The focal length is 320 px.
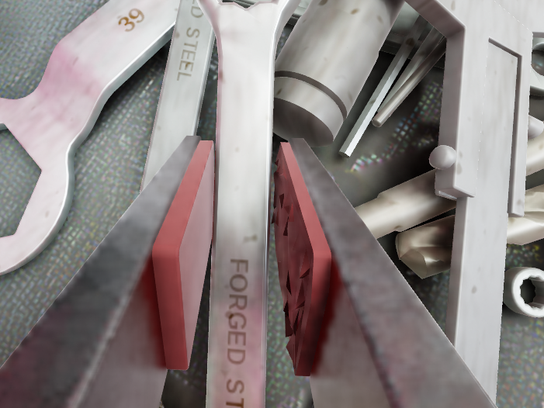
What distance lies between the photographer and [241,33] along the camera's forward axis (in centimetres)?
7.0

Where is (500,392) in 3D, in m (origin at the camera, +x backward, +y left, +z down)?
(-0.107, -0.068, 0.056)

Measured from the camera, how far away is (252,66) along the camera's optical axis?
71 millimetres

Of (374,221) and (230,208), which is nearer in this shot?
(230,208)

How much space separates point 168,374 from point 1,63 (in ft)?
0.403

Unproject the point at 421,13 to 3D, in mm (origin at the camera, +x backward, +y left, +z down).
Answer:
(-91, -39, -51)

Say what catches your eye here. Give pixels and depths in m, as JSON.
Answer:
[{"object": "steel caliper", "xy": [482, 117], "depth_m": 0.094}, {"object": "long silver combination wrench", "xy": [229, 395], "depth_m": 0.073}, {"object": "large hex ring wrench", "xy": [85, 58], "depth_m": 0.094}]

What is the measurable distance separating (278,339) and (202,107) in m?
0.081

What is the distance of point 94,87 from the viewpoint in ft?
0.309

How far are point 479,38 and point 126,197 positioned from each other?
112mm

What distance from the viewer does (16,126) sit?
98 millimetres

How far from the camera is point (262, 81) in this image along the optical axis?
0.072m

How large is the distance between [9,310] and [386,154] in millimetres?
134

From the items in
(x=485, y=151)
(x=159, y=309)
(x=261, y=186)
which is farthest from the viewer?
(x=485, y=151)

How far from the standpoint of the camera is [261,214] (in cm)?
7.2

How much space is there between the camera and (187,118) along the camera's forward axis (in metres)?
0.095

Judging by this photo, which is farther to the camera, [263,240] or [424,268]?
[424,268]

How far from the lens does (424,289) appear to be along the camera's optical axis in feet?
0.358
